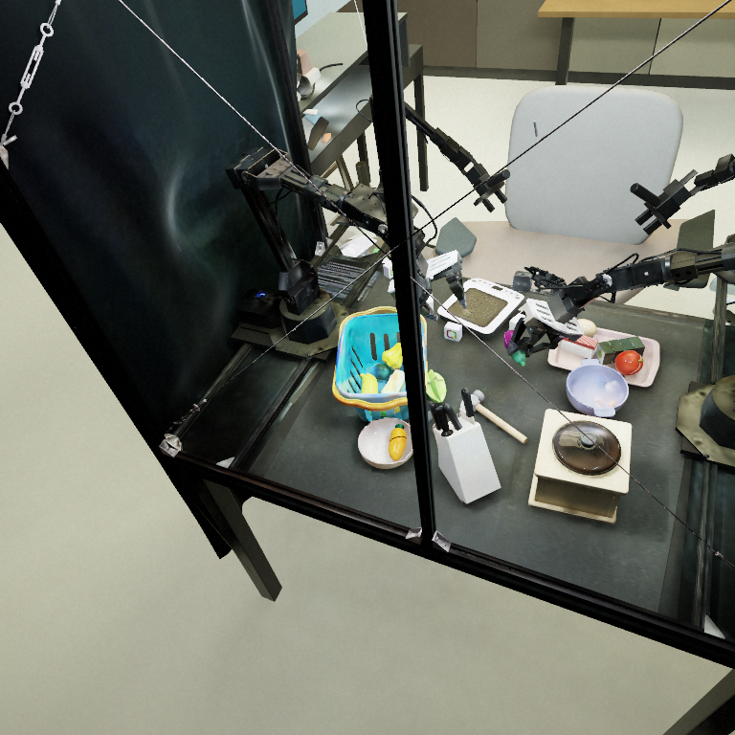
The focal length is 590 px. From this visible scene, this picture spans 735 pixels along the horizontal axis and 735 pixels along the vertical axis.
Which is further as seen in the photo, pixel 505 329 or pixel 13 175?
pixel 505 329

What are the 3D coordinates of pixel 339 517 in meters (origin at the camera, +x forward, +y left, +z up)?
(1.114, 0.054, -0.285)

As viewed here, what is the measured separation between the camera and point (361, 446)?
120.4 cm

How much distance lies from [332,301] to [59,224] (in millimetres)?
711

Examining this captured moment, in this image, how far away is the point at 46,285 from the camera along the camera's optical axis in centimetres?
92.8

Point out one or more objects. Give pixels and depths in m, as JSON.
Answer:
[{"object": "hammer", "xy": [490, 415], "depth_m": 1.220}, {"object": "bowl", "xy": [601, 399], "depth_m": 1.231}]

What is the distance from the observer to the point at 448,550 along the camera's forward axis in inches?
40.23

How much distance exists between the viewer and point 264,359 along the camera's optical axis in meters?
1.444

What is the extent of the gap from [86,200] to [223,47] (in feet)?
1.518

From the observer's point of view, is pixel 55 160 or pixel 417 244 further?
pixel 417 244

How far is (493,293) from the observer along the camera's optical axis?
145.7 centimetres

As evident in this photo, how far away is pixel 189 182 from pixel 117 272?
1.126 ft

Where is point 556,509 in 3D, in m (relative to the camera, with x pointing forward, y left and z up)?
(1.065, -0.344, -0.258)

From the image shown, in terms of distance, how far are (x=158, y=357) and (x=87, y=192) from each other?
36.0cm

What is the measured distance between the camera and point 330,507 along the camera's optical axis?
1.115 m

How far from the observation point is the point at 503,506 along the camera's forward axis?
1.094 m

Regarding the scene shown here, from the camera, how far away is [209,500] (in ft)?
4.519

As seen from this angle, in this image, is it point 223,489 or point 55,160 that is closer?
point 55,160
